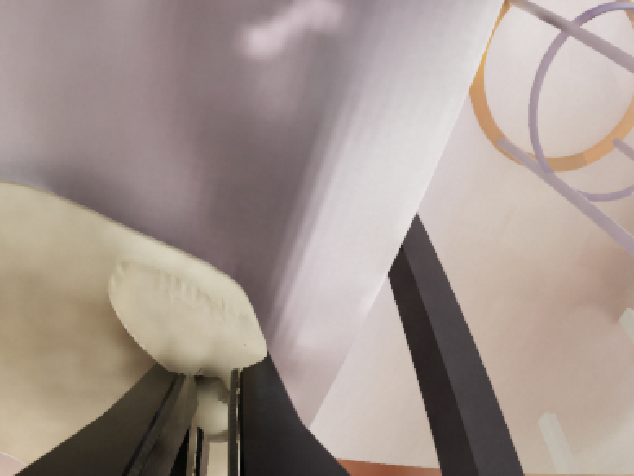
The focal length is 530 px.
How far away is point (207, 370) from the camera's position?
81 millimetres

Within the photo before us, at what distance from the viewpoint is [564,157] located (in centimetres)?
89.9

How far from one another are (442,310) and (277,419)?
0.431 meters

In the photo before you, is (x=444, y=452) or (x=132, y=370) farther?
(x=444, y=452)

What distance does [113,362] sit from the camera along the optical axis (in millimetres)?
98

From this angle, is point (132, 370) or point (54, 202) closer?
point (54, 202)

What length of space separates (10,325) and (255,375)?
0.168 feet

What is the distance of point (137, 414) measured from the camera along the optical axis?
0.064m

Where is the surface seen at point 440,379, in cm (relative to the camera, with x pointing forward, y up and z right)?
(41.2, -11.3, 10.2)

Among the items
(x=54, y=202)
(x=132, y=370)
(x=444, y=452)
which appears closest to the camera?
(x=54, y=202)

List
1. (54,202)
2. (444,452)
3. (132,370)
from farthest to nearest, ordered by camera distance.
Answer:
(444,452) → (132,370) → (54,202)

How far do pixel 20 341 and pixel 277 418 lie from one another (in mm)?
60

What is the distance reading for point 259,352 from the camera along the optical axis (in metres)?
0.089

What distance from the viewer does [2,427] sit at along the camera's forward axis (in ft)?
0.354

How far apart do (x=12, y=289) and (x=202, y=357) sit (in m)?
0.039

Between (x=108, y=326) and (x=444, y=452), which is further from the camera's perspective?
(x=444, y=452)

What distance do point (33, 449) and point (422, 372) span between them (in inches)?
14.78

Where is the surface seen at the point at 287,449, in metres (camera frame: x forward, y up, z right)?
(0.059, -0.025, -0.003)

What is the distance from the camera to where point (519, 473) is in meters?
0.335

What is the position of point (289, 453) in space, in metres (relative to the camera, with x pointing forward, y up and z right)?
(0.057, -0.025, -0.003)

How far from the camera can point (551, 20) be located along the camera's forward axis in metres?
0.628

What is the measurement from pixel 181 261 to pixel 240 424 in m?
0.032

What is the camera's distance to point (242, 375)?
0.081 metres
